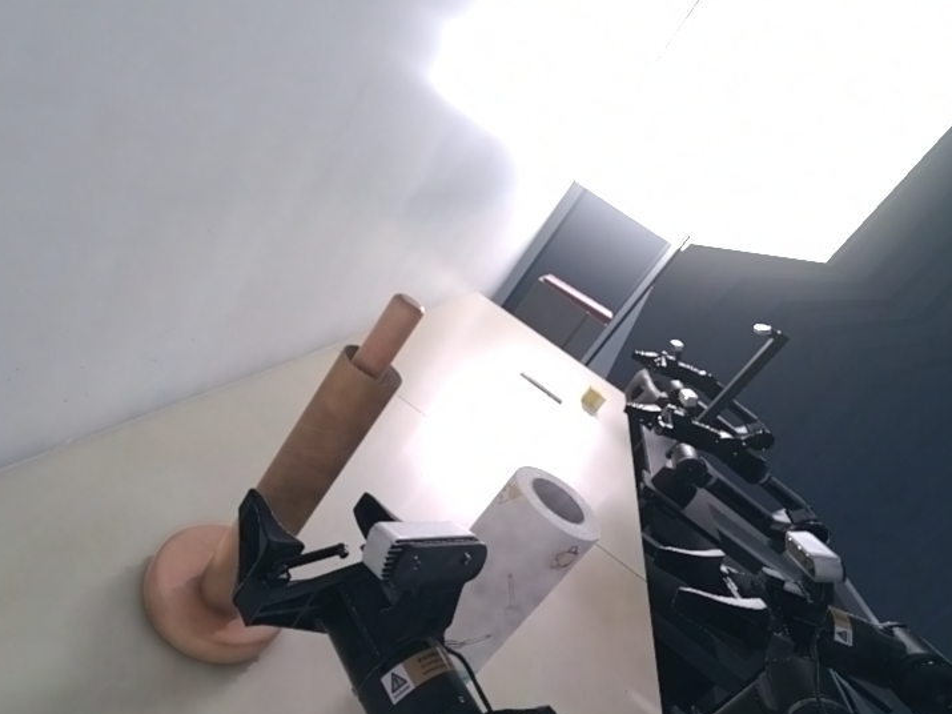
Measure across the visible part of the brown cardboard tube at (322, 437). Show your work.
Actual size ~ 4.8 cm
Opposite edges: (298, 421), (352, 456)
Size in pixels = sqrt((352 - 298)**2 + (456 - 421)**2) = 64 px
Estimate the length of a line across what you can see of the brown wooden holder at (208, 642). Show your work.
Actual size ~ 12.0 cm
Opposite edges: (171, 537), (236, 662)
Size in pixels = sqrt((236 - 171)**2 + (662 - 537)**2) = 141 px
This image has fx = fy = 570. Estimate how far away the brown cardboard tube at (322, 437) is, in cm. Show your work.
Distance from the camera = focal length * actual size / size in pixels = 570 * 4.8 / 64 = 42.8 cm
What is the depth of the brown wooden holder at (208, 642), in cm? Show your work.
Distance from the camera = focal length * actual size / size in pixels = 570 * 12.0 / 141 = 48.5 cm
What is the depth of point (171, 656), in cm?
44.0
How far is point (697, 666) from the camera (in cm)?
147.9
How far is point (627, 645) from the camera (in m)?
0.798
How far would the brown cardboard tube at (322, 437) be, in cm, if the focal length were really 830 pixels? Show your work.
Distance from the camera = focal length * actual size / size in pixels = 830 * 4.8 / 64 = 62.2 cm
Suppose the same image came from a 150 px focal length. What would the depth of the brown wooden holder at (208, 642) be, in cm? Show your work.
Distance from the camera = focal length * actual size / size in pixels = 150 * 12.0 / 141 = 12.8 cm
